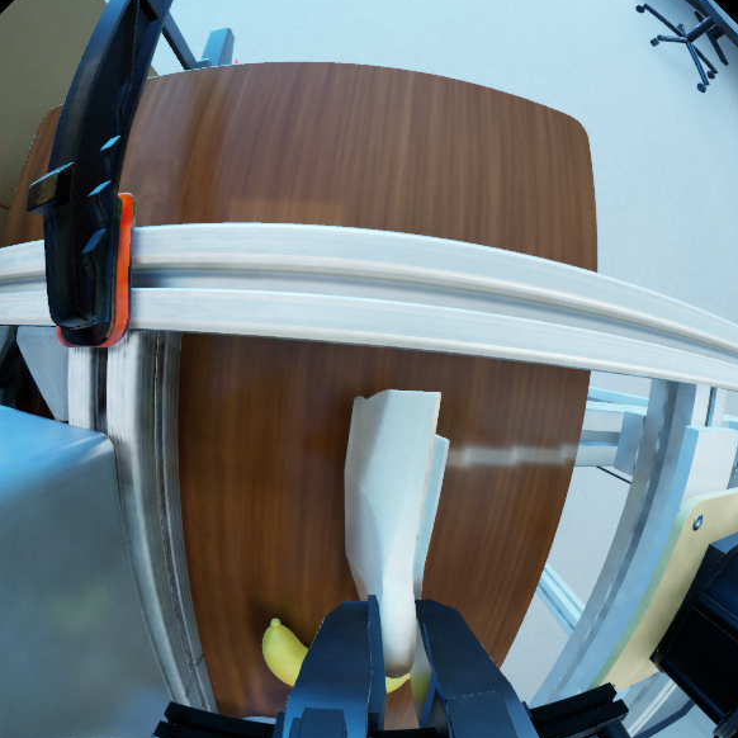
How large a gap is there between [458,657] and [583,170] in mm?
222

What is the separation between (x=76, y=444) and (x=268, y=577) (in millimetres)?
118

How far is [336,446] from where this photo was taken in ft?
0.51

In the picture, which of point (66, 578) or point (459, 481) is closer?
point (66, 578)

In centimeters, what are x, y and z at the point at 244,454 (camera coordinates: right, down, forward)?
(-5.7, 3.9, 15.3)

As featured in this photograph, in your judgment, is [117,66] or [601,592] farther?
[601,592]

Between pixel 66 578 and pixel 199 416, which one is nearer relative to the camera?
pixel 66 578

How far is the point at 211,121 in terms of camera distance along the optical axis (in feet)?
0.46

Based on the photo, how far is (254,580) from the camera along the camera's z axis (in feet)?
0.52

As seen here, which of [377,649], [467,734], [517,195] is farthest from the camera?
[517,195]

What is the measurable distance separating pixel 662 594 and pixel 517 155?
0.24 meters

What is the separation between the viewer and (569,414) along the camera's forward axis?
160 millimetres

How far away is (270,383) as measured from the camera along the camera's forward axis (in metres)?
0.15

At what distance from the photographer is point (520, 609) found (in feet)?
0.55

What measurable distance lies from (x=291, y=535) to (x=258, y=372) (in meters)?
0.08

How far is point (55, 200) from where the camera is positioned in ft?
0.23

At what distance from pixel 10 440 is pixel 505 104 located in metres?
0.27

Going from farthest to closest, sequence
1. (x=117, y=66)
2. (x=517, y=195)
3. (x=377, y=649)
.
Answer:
1. (x=517, y=195)
2. (x=117, y=66)
3. (x=377, y=649)

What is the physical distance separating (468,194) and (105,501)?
0.20m

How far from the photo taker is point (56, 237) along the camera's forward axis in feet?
0.25

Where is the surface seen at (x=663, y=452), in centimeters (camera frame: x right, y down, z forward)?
(17.2, 4.7, 15.2)

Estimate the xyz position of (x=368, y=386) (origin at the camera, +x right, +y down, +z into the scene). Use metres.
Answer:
(0.000, 0.007, 0.154)

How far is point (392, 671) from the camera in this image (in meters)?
0.07
